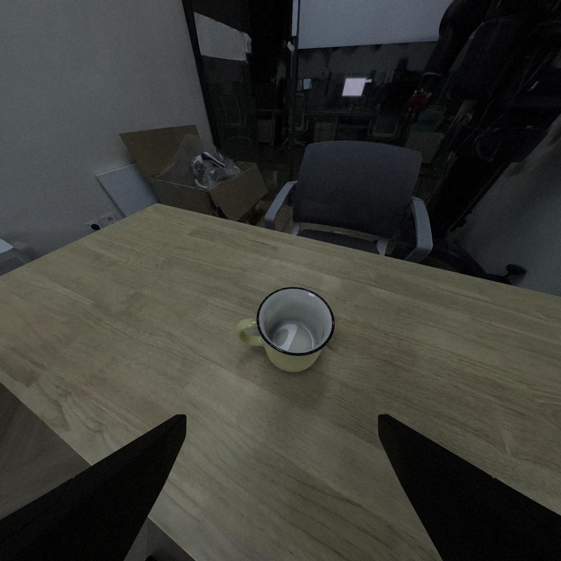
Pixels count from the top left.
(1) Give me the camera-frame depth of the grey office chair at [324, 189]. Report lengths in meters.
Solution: 0.798 m
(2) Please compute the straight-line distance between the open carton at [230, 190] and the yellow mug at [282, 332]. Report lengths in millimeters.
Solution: 1409 mm
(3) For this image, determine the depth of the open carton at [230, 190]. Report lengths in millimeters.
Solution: 1377 mm
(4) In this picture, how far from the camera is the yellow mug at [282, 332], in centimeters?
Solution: 28.2 cm
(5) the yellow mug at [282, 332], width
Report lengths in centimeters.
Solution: 9.2 cm
